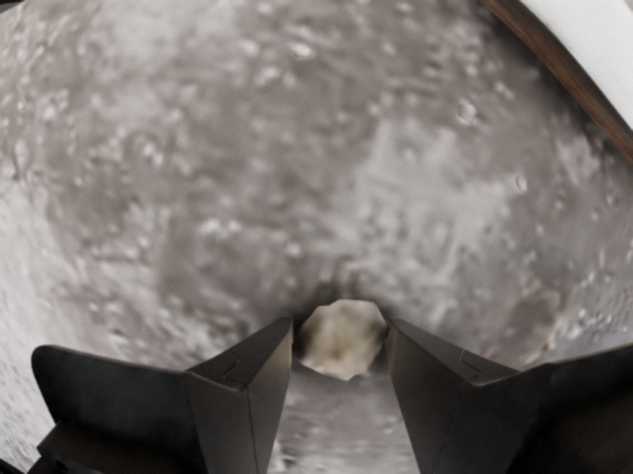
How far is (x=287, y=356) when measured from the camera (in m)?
0.089

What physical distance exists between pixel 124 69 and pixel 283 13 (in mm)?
59

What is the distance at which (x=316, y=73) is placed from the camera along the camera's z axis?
0.092 meters

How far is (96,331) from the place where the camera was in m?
0.112

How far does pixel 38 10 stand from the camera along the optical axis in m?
0.082

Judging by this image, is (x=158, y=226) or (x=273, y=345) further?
(x=158, y=226)

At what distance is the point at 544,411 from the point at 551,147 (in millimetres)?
100

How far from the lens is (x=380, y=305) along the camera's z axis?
107 millimetres

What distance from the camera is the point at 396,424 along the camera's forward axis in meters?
0.119

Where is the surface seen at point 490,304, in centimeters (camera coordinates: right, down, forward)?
(6.4, 2.5, 10.7)

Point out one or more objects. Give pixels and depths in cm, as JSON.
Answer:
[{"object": "buff pebble", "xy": [357, 334], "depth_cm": 9.7}]

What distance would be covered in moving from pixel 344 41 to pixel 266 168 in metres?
0.048

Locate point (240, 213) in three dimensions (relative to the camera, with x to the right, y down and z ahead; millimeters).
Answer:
(-24, -7, 101)

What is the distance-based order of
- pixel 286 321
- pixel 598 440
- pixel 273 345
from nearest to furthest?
pixel 598 440 → pixel 273 345 → pixel 286 321

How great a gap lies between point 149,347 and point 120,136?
8.1 cm

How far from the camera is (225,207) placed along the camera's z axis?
0.101m

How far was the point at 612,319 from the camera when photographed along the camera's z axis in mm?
110
